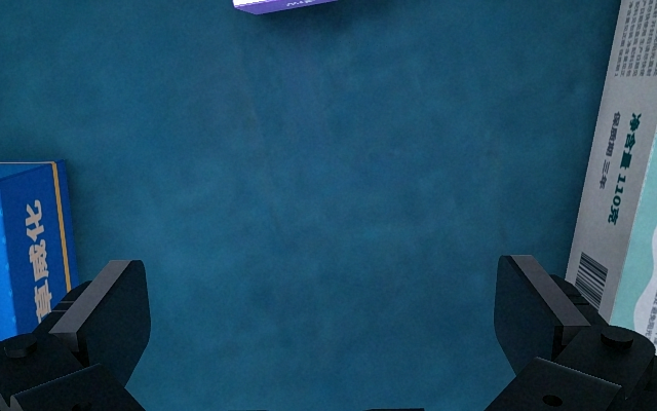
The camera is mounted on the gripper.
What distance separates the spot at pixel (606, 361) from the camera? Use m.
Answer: 0.098 metres
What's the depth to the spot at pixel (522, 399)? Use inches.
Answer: 3.2 inches
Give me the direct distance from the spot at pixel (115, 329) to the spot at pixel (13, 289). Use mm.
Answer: 93 millimetres
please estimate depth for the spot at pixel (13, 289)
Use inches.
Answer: 7.8 inches
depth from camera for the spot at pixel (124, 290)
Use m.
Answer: 0.133 metres
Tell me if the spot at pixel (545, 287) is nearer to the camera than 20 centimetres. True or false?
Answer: true
